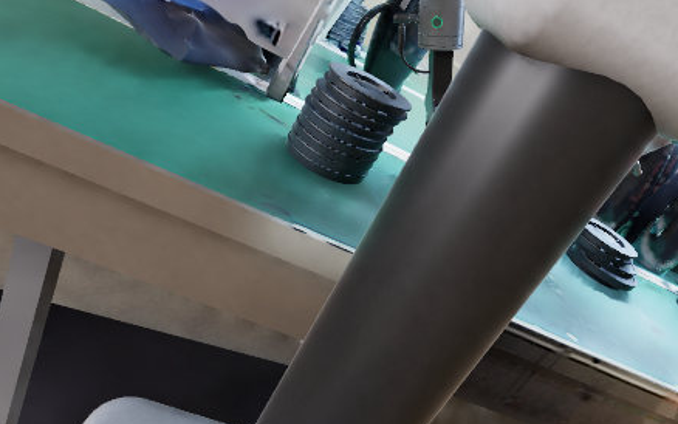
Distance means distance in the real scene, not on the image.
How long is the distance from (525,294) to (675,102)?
14.9 centimetres

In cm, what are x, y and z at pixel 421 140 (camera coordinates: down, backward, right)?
(-4.9, -33.1, 5.7)

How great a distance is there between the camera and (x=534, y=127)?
0.863 ft

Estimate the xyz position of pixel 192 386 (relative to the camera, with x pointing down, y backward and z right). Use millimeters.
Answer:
(381, -1126, -314)

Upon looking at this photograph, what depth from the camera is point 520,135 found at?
10.53 inches

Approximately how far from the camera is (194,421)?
774 mm

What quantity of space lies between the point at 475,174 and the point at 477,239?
40 millimetres

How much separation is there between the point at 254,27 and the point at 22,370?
1.857ft

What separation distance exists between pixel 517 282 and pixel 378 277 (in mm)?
93

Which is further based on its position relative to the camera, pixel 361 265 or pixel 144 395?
pixel 144 395

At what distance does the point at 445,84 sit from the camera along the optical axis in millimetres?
620

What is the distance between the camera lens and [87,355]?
1088mm

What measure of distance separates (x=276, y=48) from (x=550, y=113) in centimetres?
53.1

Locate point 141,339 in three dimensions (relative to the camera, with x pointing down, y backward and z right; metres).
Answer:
(0.288, -1.174, -0.439)

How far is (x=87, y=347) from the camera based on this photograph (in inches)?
43.42

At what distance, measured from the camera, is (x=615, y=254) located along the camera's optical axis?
70.9cm

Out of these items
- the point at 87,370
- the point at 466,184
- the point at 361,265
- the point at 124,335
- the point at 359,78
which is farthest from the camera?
the point at 124,335

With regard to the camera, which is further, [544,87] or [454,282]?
[454,282]

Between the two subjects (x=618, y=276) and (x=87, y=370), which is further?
(x=87, y=370)

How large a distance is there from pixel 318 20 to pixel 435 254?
0.482 metres

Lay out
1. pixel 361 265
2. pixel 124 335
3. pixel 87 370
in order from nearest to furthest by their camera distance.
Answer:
pixel 361 265 < pixel 87 370 < pixel 124 335

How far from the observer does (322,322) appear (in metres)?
0.393

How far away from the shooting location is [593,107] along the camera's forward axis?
9.86 inches
